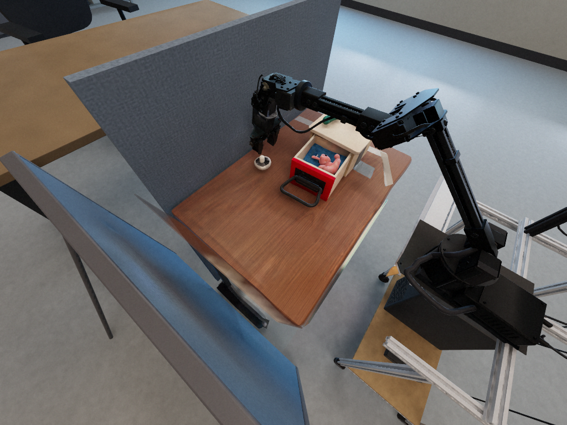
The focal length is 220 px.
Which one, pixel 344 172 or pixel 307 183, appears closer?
pixel 307 183

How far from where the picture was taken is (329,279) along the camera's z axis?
45.5 cm

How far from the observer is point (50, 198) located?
16.96 inches

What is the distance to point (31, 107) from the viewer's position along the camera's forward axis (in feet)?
2.282

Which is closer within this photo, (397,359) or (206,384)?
(206,384)

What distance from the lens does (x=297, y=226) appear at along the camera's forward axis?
0.521m

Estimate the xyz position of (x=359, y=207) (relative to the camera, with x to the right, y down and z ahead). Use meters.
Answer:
(0.196, -0.012, 0.560)

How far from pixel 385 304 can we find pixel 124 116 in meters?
1.084

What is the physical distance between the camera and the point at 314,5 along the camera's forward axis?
537mm

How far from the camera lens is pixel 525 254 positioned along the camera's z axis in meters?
0.513

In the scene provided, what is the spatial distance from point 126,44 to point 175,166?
3.113 feet

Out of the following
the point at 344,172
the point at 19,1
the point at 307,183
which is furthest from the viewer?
the point at 19,1

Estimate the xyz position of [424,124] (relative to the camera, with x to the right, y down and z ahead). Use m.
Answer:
(0.180, -0.112, 0.274)

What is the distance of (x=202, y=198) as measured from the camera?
54.9cm

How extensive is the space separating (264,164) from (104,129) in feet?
1.142

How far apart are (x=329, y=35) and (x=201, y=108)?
0.502 meters

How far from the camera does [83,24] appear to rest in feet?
4.627
